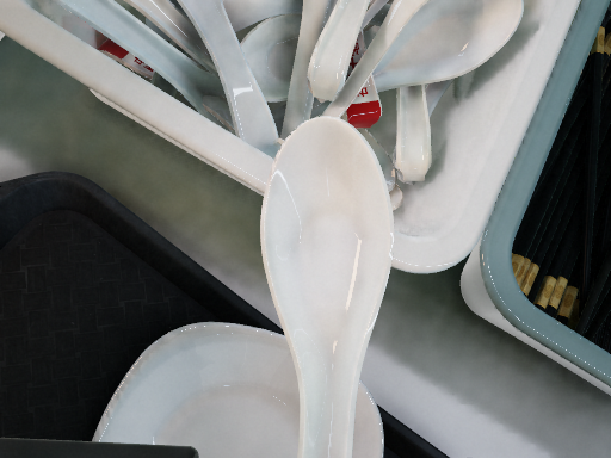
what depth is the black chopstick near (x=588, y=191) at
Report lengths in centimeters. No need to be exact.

38cm

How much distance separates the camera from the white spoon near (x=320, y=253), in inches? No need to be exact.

8in

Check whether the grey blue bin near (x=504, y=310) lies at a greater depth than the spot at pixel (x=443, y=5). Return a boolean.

false

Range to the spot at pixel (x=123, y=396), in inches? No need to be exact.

10in

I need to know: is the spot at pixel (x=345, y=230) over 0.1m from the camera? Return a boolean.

true

